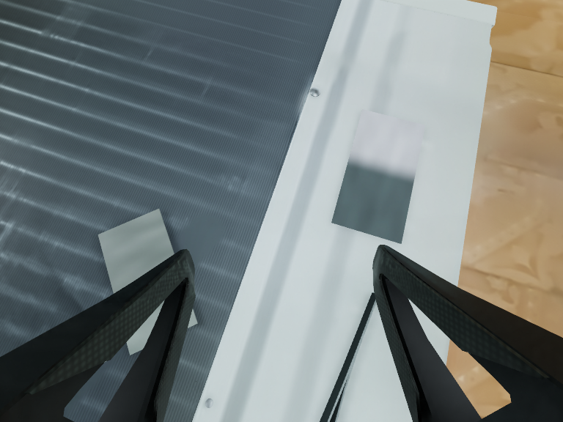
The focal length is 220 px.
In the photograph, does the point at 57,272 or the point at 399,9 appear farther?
the point at 399,9

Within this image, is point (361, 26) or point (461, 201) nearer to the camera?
point (461, 201)

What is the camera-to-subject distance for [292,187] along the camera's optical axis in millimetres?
175

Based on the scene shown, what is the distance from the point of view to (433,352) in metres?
0.075

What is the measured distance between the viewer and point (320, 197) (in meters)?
0.172

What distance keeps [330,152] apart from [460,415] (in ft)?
0.525

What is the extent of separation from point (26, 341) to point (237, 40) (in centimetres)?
30.0

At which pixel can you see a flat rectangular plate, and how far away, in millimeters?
[375,190], 171 millimeters

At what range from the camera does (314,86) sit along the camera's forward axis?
7.59 inches

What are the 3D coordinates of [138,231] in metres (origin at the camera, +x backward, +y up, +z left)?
(-0.168, -0.016, 0.111)

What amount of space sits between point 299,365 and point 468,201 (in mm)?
176

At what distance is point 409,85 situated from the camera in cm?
19.2

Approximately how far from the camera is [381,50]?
0.201m

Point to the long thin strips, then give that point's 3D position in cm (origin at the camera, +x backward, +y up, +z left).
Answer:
(338, 390), at (-14.1, -11.8, -3.7)

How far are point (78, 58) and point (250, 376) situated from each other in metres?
0.320

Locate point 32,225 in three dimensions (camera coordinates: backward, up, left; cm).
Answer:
(-17.4, -1.2, 20.1)

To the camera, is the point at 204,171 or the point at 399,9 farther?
the point at 399,9

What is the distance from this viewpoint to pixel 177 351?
8.0 centimetres

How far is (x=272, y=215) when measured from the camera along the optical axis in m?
0.170
